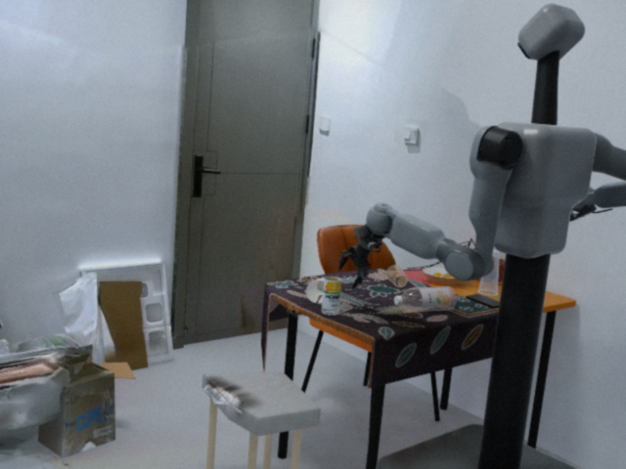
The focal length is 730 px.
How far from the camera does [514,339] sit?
2.214 metres

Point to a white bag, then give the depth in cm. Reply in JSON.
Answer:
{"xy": [69, 297], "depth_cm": 331.1}

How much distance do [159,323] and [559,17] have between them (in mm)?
2511

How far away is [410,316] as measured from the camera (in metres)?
2.521

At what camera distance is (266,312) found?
2722mm

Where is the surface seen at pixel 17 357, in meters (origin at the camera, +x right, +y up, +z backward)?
(-1.127, -0.468, -2.799)

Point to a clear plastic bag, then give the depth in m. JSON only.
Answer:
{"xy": [54, 370], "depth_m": 2.717}

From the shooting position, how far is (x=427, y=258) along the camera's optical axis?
222.5 centimetres

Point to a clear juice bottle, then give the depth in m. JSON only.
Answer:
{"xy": [441, 299], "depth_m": 2.578}

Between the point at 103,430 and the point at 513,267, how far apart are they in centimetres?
170.3

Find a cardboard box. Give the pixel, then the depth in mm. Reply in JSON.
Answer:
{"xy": [84, 425], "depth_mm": 2796}

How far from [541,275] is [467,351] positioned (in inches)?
19.48

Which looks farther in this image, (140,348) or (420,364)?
(140,348)

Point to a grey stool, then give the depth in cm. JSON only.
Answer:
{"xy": [273, 392], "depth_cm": 248.7}

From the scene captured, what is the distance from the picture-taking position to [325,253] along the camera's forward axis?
127.91 inches

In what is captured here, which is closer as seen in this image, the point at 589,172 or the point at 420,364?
the point at 589,172

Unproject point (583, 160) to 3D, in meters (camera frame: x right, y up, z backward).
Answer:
(0.787, 0.215, -2.138)

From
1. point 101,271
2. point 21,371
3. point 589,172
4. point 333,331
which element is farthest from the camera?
point 101,271

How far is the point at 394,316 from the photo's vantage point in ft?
8.209

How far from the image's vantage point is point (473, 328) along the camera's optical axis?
8.386 feet

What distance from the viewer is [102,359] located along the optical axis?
11.707ft

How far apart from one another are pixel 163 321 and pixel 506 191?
88.11 inches
